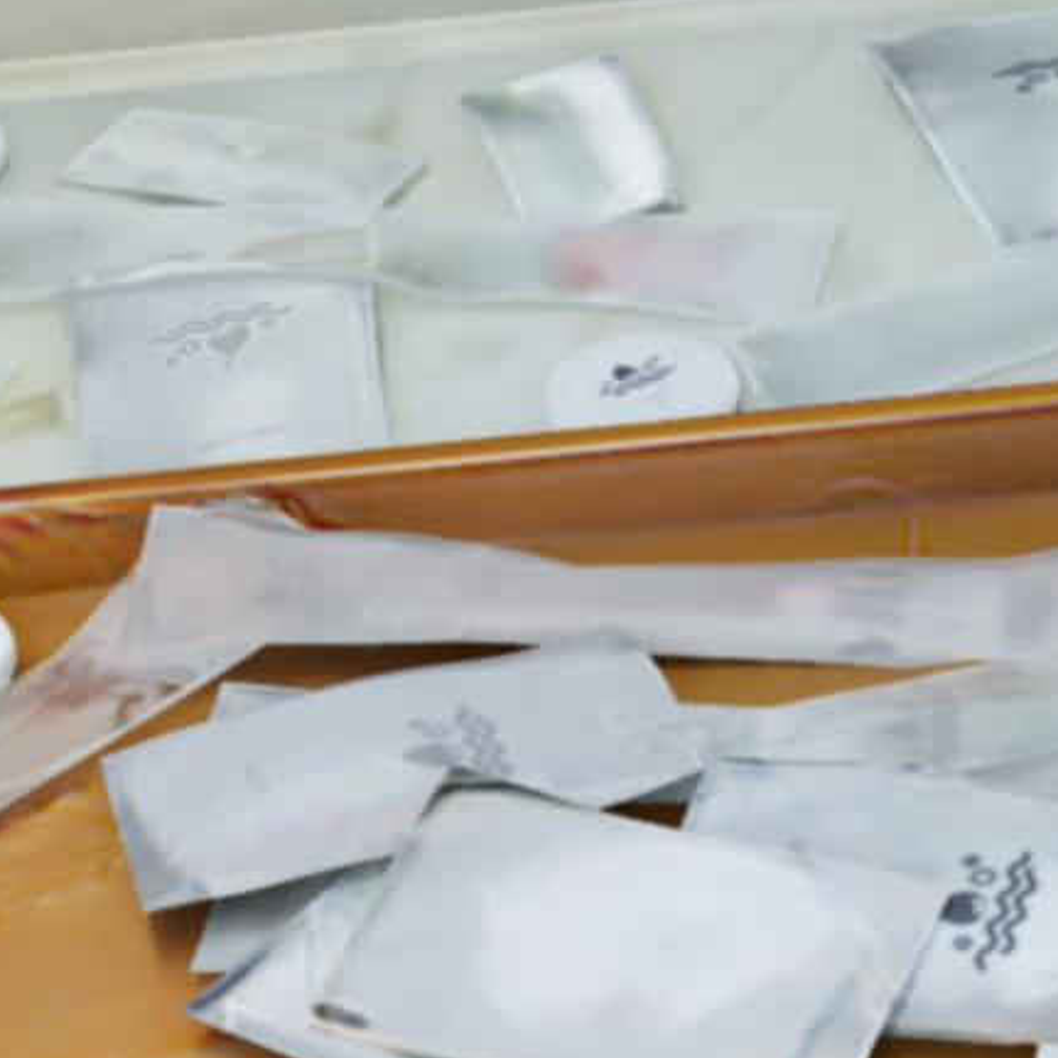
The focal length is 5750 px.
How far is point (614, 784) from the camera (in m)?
1.103
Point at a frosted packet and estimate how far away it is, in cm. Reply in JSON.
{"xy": [504, 951], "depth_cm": 106.3}
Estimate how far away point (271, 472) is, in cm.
119.6
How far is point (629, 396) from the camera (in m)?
1.236
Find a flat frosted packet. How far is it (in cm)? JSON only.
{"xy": [376, 757], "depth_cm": 111.6}
